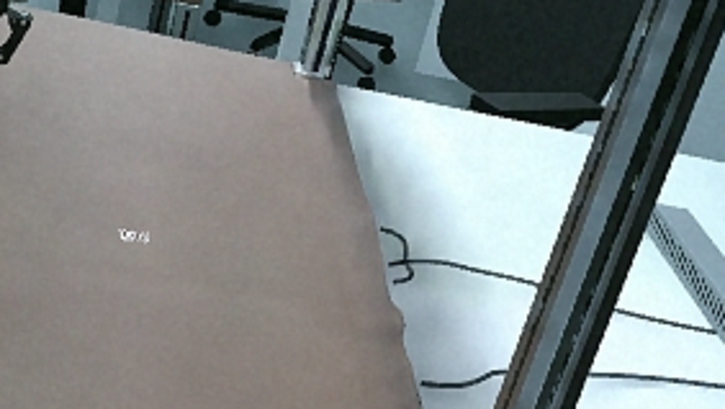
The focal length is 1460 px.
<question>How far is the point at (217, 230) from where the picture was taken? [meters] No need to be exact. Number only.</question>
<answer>1.6</answer>
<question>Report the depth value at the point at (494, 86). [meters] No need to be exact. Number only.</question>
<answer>2.9</answer>
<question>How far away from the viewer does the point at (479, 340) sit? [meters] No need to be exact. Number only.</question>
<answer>1.6</answer>
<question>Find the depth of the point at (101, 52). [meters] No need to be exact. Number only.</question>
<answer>2.0</answer>
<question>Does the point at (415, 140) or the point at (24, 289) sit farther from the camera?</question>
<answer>point at (415, 140)</answer>
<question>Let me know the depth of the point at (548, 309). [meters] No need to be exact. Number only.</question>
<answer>1.0</answer>
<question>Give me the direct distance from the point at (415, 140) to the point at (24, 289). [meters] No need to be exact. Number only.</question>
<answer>0.8</answer>
